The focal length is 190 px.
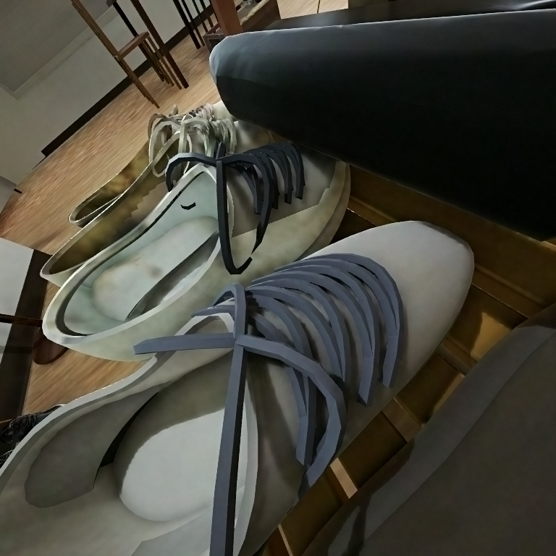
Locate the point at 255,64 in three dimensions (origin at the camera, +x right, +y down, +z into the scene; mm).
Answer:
(-13, -118, 103)

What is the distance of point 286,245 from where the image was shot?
0.336 feet

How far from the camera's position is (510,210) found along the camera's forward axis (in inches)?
1.93

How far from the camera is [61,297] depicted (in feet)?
0.377

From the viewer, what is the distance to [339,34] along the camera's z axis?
7.7 cm

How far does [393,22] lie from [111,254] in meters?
0.188

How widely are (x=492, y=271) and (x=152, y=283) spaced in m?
0.214

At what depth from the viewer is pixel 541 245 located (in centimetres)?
9.3

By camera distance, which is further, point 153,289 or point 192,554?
point 153,289

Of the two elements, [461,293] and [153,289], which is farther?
[153,289]

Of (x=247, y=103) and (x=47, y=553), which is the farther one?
(x=247, y=103)

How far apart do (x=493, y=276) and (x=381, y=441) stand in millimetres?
99

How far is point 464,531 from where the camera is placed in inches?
1.61

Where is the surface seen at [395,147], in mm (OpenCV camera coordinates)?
(39, -43, 62)

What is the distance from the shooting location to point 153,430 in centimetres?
10.7

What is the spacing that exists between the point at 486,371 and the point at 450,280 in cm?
4.1

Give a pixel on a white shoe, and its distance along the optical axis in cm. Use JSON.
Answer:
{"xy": [137, 444], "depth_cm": 10.7}

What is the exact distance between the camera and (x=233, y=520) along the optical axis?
0.033 m
